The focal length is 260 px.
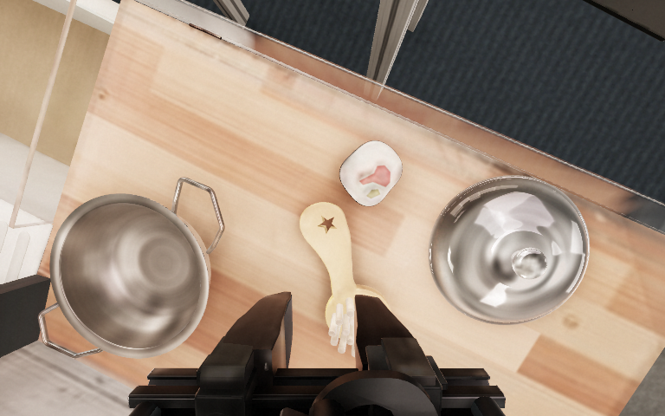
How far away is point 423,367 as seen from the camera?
0.210ft

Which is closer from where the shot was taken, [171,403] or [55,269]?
[171,403]

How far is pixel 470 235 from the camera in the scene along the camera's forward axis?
0.473ft

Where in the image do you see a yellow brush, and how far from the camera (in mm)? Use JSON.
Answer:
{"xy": [338, 250], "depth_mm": 153}

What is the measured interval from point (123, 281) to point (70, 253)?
0.034 metres

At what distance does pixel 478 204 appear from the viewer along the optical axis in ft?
0.473

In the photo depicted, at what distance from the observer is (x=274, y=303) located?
0.098 meters

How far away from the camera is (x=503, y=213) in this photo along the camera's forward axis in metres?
0.141

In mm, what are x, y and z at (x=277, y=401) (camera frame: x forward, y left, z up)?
(66, 14, -50)

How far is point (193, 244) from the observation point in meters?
0.138

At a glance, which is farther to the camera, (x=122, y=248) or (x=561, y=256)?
(x=122, y=248)

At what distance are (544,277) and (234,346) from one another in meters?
0.161

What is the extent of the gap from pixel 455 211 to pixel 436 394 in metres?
0.108

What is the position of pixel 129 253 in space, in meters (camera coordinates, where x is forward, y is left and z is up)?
(0.171, 0.136, -0.031)

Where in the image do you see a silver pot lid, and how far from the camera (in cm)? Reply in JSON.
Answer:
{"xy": [528, 240], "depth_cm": 14.0}

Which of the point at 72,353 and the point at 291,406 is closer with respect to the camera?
the point at 291,406

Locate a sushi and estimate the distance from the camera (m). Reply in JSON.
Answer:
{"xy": [380, 170], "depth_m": 0.134}

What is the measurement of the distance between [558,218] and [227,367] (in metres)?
0.172

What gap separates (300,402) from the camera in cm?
6.6

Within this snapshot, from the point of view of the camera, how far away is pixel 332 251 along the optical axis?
0.506 feet
